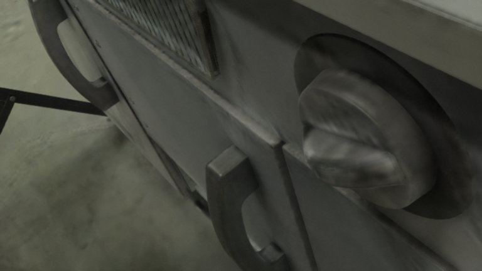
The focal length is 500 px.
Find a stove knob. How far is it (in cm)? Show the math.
Location: (348, 138)
Edge pixels: (305, 87), (417, 199)
Span in the image = √((417 − 305)² + (199 − 87)²) = 158 px
Physical span ≈ 3.8 cm
Depth = focal length × physical span ÷ span in the image = 500 × 3.8 ÷ 158 = 12.0 cm
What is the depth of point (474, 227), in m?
0.122
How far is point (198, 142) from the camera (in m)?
0.302
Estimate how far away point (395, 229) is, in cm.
15.6
